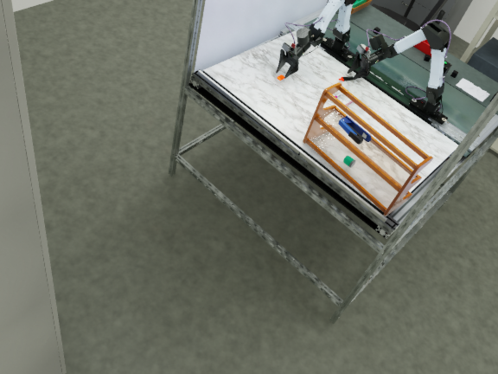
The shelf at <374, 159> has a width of 0.30 m.
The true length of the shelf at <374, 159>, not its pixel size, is 0.50 m.
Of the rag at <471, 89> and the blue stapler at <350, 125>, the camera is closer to the blue stapler.
